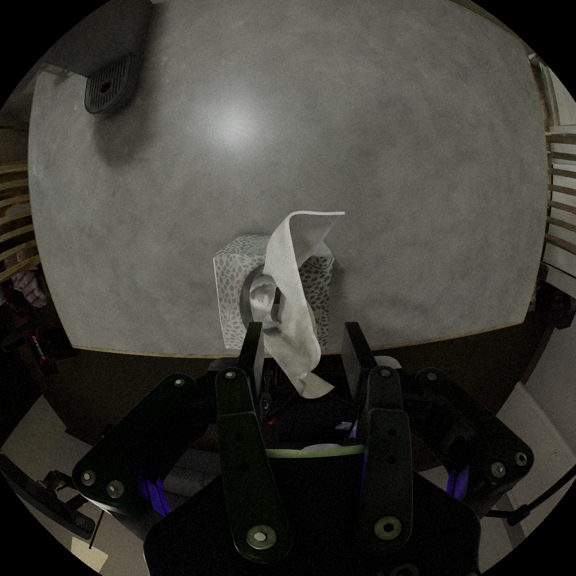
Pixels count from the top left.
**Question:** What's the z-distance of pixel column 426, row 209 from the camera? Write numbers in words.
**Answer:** Three hundred ten millimetres

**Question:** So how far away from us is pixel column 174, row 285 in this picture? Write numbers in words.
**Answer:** Three hundred sixty-three millimetres

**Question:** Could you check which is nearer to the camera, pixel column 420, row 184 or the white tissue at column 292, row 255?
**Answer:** The white tissue at column 292, row 255

